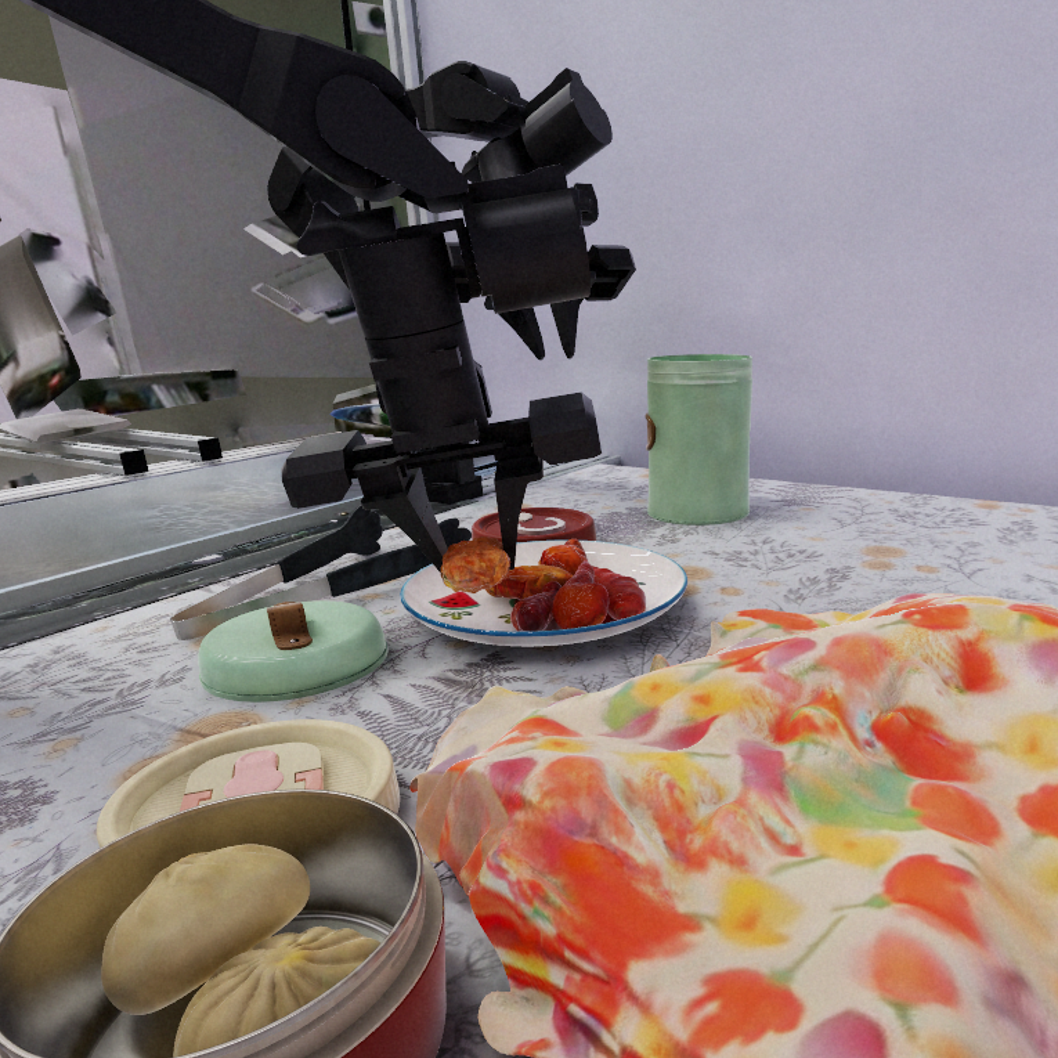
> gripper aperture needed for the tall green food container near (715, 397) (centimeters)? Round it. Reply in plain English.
Best guess: 10 centimetres.
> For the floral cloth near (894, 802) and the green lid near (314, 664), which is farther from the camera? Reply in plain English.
That would be the green lid.
